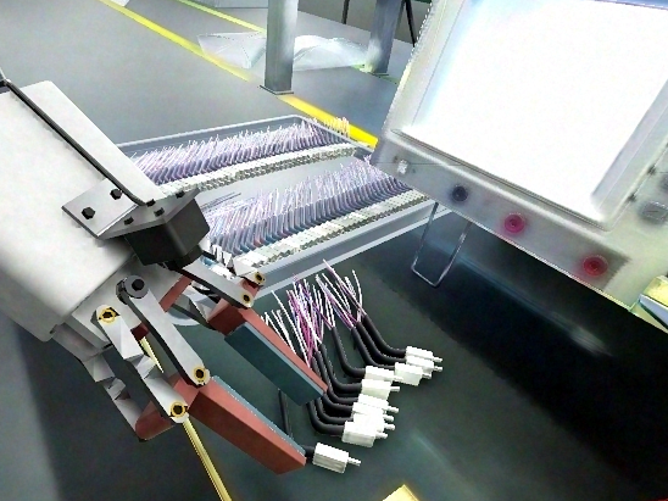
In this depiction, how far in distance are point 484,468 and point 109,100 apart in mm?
716

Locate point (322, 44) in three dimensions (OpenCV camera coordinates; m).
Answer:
(-0.033, -0.509, 1.099)

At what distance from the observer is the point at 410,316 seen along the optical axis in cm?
35.1

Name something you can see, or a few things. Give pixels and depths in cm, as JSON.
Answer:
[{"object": "black wire harness", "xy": [394, 352], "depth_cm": 30.3}, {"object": "pale grey package", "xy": [230, 44], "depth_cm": 109.0}]

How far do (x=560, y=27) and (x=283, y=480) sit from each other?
0.290 m

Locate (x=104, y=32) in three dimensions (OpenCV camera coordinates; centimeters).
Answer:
(-58.9, -55.6, 108.5)

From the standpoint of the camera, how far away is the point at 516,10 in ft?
0.893

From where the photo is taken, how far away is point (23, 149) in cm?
16.1

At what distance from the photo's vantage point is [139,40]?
105.2cm

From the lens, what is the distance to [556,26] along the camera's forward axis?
25.7 centimetres

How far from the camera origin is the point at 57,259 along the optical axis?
5.89 inches

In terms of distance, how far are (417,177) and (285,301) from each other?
138mm

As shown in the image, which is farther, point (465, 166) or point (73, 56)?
point (73, 56)

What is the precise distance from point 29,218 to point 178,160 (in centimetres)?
38.4

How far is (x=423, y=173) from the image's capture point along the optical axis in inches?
12.58

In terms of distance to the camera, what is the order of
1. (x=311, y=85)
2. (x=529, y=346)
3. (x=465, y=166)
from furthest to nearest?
(x=311, y=85) → (x=529, y=346) → (x=465, y=166)

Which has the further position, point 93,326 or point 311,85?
point 311,85

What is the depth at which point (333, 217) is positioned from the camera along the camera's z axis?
44.4 cm
